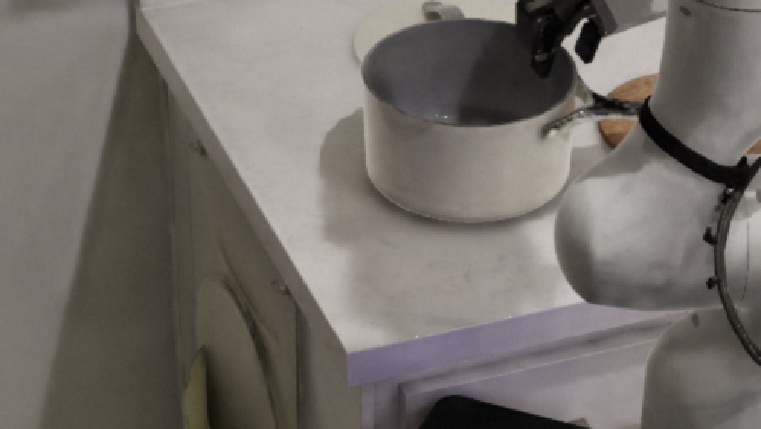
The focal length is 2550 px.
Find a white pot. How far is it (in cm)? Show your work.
Location: (420, 86)
Edge pixels: (364, 119), (599, 119)
Size in the image = 599 - 364 = 235 px
Actual size ≈ 21.4 cm
Distance = focal length · actual size / size in the image = 2550 · 21.4 / 235 = 232.2 cm
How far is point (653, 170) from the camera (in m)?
1.76
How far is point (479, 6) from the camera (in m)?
2.66
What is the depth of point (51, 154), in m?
2.72
